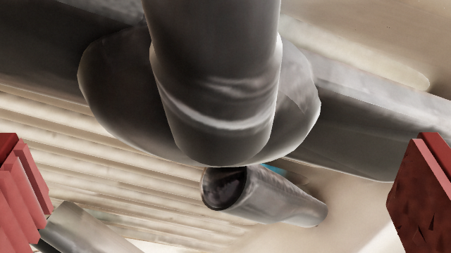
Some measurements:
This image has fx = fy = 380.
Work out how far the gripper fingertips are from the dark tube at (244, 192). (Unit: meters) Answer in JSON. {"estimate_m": 0.114}
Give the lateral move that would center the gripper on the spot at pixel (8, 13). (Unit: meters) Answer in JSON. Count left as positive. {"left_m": 0.069}
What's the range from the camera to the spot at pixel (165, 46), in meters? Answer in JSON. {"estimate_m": 0.089}
